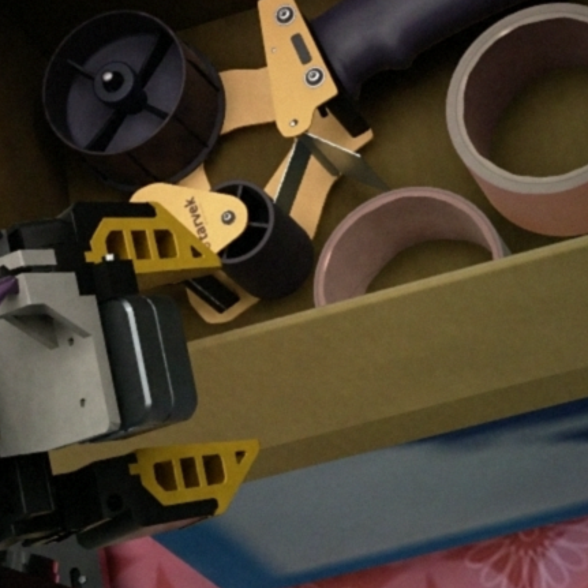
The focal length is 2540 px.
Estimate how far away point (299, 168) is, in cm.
112.8
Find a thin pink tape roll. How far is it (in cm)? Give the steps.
Position in the image: (358, 231)
Edge pixels: (319, 258), (484, 214)
Size in the image = √((484 − 319)² + (258 − 214)²) = 171 px
True size ≈ 7.5 cm
Depth = focal length × true size / size in the image = 2540 × 7.5 / 171 = 111.4 cm
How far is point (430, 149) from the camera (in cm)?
116.0
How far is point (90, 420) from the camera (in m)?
0.802
